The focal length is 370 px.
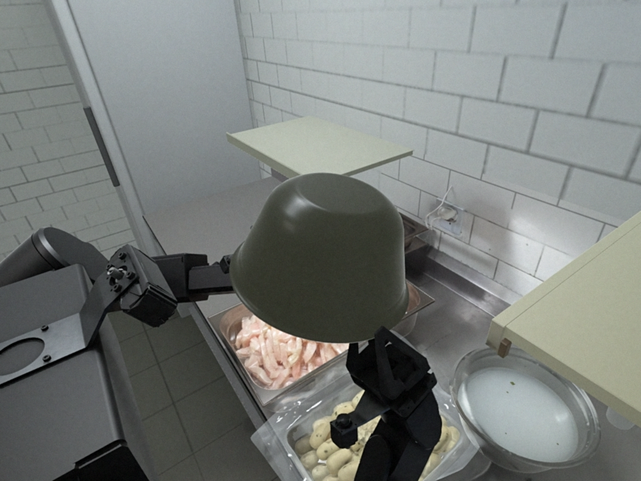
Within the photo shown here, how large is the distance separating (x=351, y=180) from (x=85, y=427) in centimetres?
39.0

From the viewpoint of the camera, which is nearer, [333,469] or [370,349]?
[370,349]

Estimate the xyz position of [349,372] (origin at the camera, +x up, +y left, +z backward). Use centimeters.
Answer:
(-17.6, -3.9, -49.3)

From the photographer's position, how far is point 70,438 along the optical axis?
249 mm

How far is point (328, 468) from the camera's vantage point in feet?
2.326

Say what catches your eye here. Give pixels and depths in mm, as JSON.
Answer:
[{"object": "pale yellow oval food", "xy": [342, 458], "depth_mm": 715}, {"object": "olive-grey mixing bowl", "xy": [323, 258], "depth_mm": 413}]

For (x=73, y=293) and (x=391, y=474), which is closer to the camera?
(x=73, y=293)

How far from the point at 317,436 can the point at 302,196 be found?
0.558 metres

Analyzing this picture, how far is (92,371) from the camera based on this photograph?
0.968 feet

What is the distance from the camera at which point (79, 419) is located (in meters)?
0.260

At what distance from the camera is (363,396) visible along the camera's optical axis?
1.592 feet

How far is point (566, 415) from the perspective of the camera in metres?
0.740

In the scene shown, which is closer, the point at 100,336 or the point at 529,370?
the point at 100,336

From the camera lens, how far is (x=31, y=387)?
285 millimetres

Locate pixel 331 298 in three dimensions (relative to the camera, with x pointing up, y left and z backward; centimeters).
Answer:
(-6.7, -1.2, -42.5)

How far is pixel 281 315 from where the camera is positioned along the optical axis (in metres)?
0.438

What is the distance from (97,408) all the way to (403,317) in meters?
0.787

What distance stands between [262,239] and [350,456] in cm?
52.0
